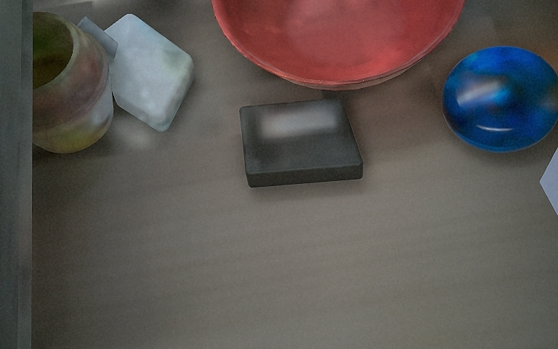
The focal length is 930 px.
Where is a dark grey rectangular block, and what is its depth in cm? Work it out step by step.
Pixel: (320, 140)
Edges: (242, 147), (355, 137)
Size in pixels = √((355 - 242)² + (147 - 137)²) = 113 px
Real size ≈ 6.8 cm
Distance = focal length × real size / size in pixels = 930 × 6.8 / 113 = 56.0 cm
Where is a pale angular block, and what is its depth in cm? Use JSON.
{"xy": [136, 48], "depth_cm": 58.0}
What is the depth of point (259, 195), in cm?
56.8
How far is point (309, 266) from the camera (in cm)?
54.4
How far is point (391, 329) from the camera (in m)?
0.52
